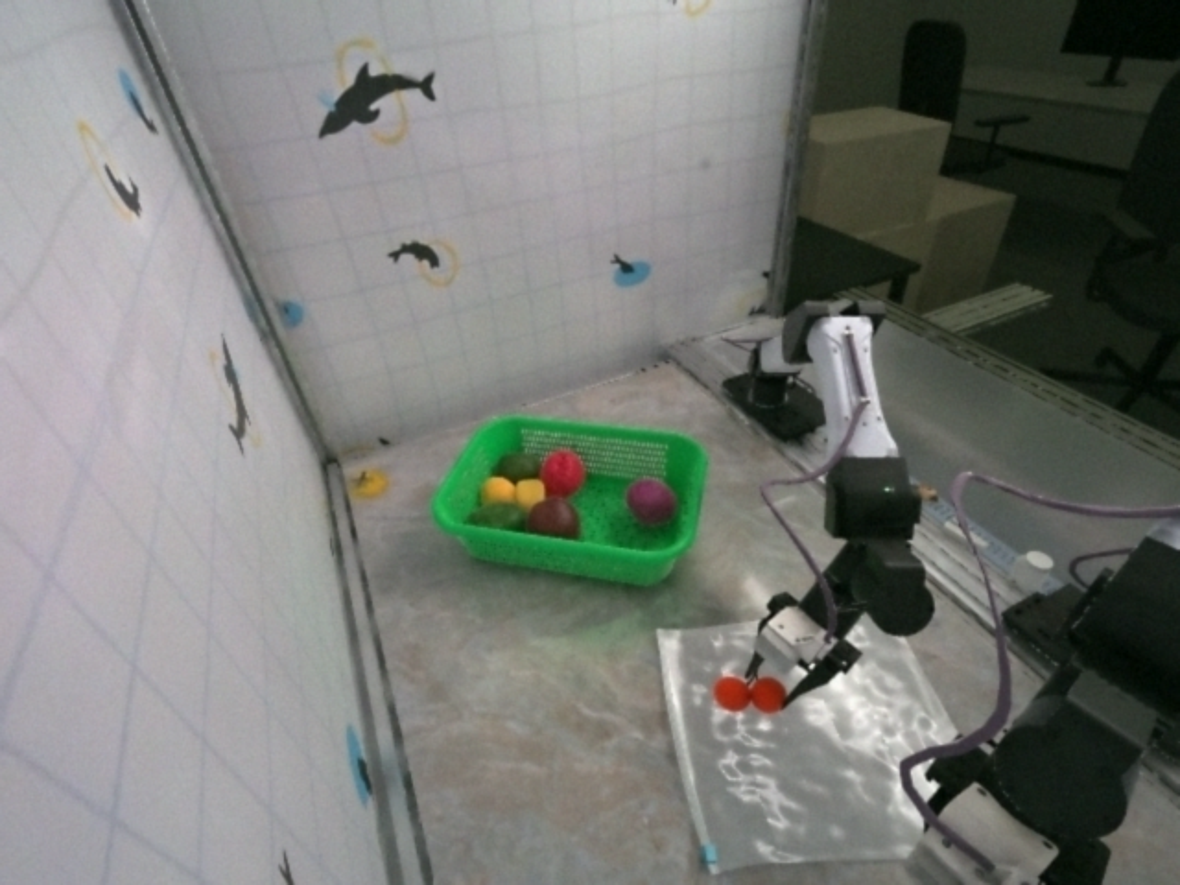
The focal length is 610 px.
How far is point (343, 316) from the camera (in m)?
1.038
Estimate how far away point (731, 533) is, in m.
0.913
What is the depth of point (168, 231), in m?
0.633
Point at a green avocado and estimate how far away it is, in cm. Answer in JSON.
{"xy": [515, 463], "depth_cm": 98.2}
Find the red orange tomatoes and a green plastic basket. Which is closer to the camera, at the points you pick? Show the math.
Red orange tomatoes: pixel (766, 696), depth ≈ 65.5 cm
Green plastic basket: pixel (679, 448), depth ≈ 94.7 cm
Depths: 65.5 < 94.7
Closer: red orange tomatoes
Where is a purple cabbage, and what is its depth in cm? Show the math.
Pixel: (649, 504)
Edges: (625, 501), (676, 501)
Size in the image = 676 - 625 = 51 px
True size ≈ 7.5 cm
Distance = focal length × true size / size in the image = 610 × 7.5 / 51 = 89.7 cm
